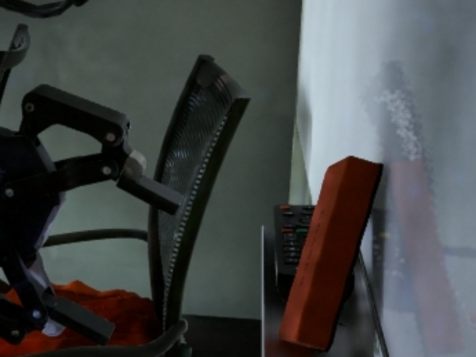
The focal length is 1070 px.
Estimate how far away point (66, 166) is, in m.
0.61
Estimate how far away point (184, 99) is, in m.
1.76
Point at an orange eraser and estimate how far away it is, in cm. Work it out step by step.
Pixel: (326, 268)
Edges: (303, 345), (358, 157)
Size in the image = sqrt((358 - 303)^2 + (345 - 157)^2) = 196 px
Actual size ≈ 11.0 cm
Depth = focal length * actual size / size in the image = 1070 * 11.0 / 196 = 60.1 cm
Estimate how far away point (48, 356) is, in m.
1.38
